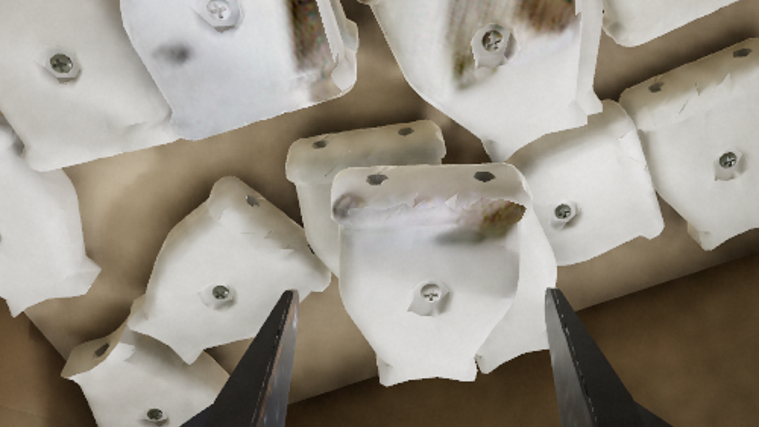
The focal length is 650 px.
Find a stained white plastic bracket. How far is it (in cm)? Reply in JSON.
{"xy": [428, 262], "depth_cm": 12.0}
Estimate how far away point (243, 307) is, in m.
0.161
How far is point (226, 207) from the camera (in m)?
0.148
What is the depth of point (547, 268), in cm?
14.3
